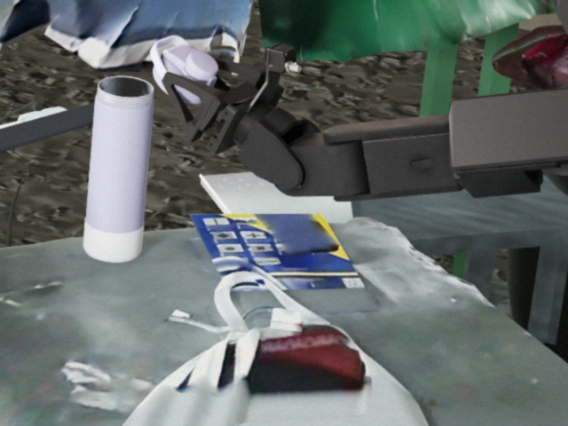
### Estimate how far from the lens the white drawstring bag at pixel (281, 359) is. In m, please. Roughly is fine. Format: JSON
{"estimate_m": 3.0}

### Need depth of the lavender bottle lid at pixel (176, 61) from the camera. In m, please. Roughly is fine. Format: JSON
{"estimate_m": 3.0}

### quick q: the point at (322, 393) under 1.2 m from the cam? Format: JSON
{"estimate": false}

